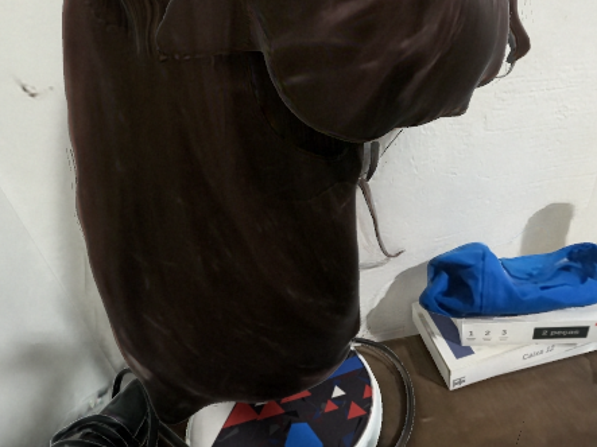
distance the dark brown wig at pixel (x=282, y=85) to the blue cloth pouch at pixel (x=476, y=291) (millimetres) ... 211
distance pixel (x=208, y=326) to pixel (x=320, y=177) (millimetres) ... 98
distance pixel (x=162, y=175) to pixel (x=307, y=27) (millimetres) ... 94
distance pixel (x=70, y=302) to pixel (x=174, y=440) (millimetres) ... 151
